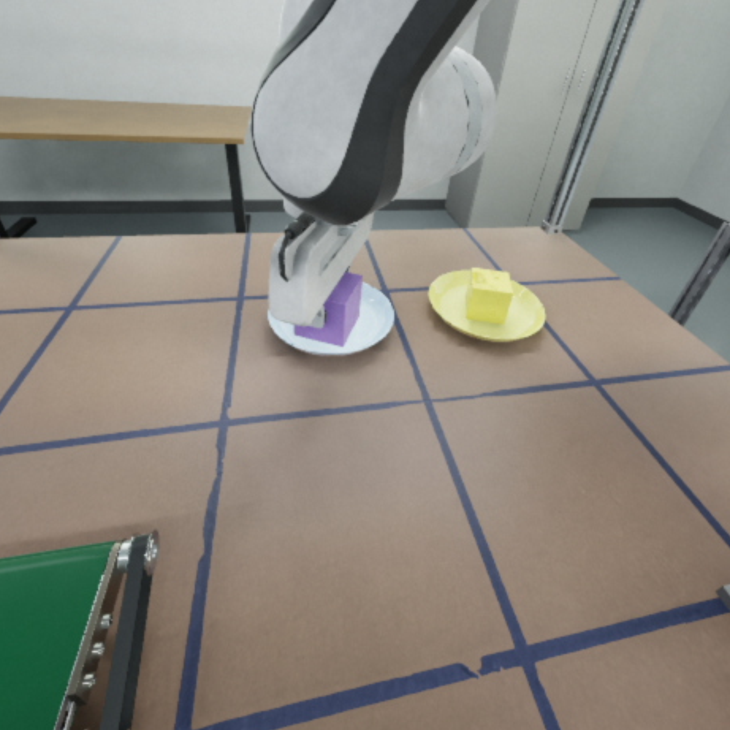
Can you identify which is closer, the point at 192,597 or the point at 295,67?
the point at 295,67

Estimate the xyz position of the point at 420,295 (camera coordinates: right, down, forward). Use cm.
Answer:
(9.6, -13.2, 66.9)

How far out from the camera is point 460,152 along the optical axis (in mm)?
237

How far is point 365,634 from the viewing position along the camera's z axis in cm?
35.6

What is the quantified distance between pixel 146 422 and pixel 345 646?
294mm

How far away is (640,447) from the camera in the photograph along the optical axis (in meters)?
0.484

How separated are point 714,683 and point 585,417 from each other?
23.5 cm

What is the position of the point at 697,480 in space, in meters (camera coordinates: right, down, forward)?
(0.359, 0.112, 0.460)

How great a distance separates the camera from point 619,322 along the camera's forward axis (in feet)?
2.131

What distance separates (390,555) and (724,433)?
1.435 ft

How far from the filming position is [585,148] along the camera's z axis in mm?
732

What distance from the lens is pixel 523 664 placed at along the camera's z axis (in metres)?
0.349

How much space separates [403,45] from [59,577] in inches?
14.77

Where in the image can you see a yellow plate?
(450,307)

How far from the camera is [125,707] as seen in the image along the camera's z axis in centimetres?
29.9

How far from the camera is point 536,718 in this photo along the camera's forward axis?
0.331 metres

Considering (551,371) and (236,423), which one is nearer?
(236,423)

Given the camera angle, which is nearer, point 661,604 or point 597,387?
point 661,604

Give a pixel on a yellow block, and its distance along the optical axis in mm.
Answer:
[486, 295], 584 mm
